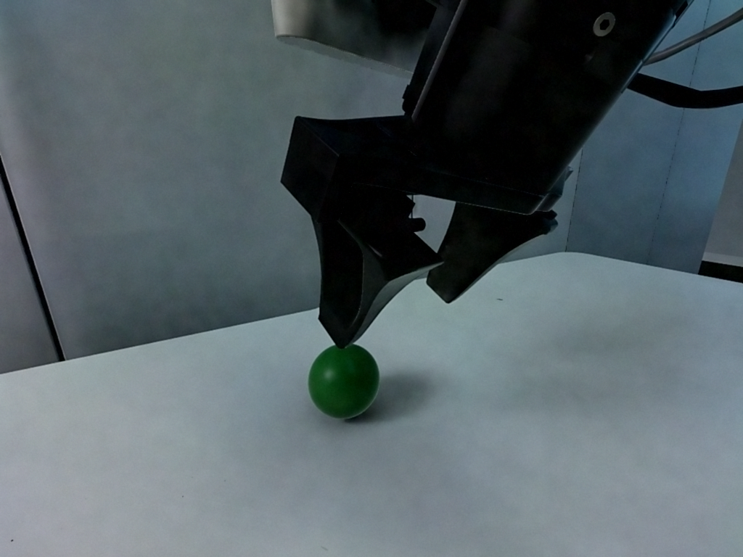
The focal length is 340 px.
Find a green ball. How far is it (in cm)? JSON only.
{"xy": [332, 387], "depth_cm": 19.0}
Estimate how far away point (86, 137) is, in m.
0.291
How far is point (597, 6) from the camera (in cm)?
8.6
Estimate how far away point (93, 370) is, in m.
0.264
